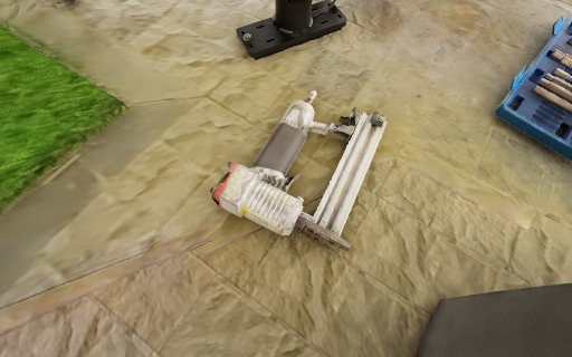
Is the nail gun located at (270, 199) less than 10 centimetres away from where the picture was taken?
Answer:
No.
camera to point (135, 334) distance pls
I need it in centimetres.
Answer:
29.4 centimetres.
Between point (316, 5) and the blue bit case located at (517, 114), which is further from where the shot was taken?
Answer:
Point (316, 5).
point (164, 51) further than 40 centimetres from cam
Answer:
Yes.
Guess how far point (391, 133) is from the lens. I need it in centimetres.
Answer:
41.0 centimetres.
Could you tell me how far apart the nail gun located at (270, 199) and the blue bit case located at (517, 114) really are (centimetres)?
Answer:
39.4 centimetres.
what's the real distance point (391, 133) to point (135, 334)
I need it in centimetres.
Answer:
42.6 centimetres.
